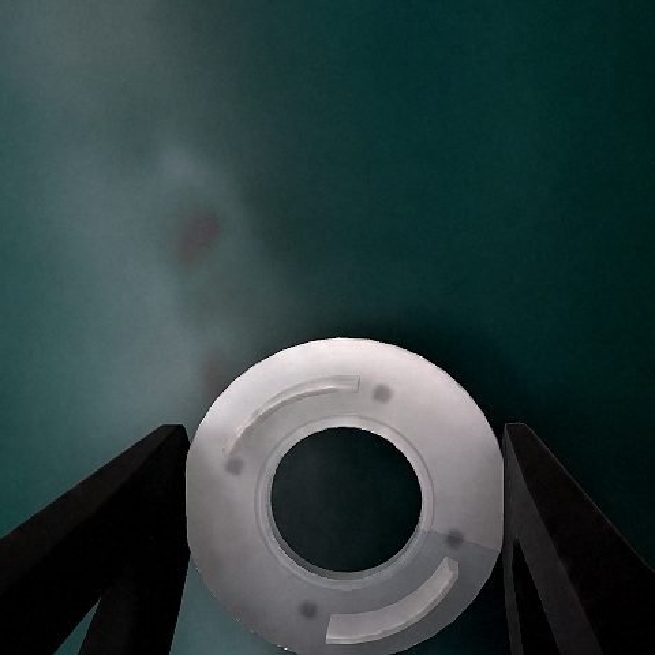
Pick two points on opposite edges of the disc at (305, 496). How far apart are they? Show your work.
Physical size ≈ 4.4 cm
Opposite edges: (185, 496), (503, 496)
Size in the image = 503 − 185 = 318 px
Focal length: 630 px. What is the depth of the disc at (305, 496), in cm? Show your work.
Distance = focal length × physical size ÷ size in the image = 630 × 4.4 ÷ 318 = 8.7 cm
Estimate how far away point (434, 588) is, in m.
0.08
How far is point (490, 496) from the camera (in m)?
0.09
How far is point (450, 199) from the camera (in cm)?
10.4
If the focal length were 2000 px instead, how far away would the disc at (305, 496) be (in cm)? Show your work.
Distance = focal length × physical size ÷ size in the image = 2000 × 4.4 ÷ 318 = 27.7 cm
